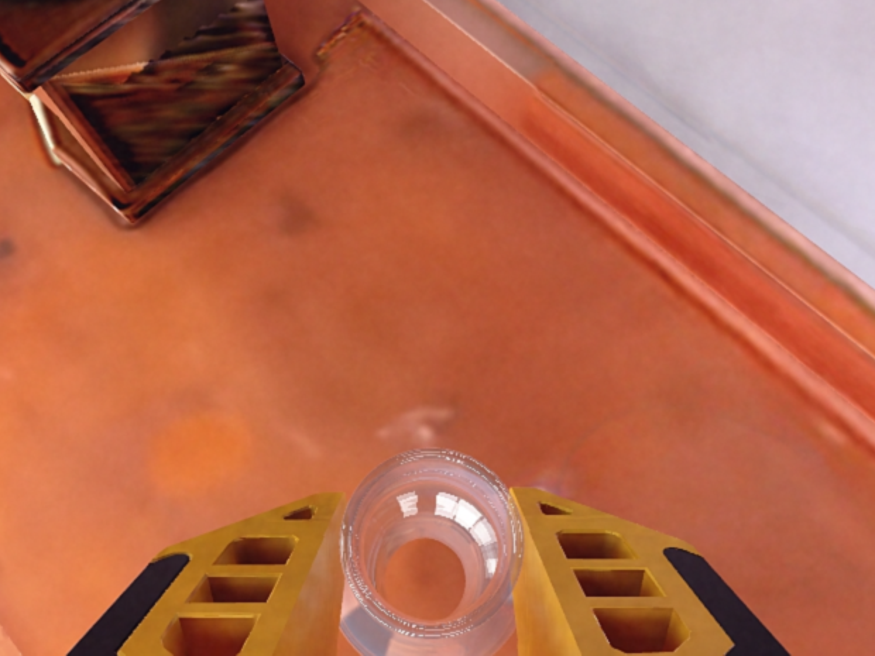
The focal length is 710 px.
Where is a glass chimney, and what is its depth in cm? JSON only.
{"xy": [371, 536], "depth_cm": 19.1}
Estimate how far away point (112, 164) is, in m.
0.244
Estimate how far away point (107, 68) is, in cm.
21.6
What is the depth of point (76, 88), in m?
0.212
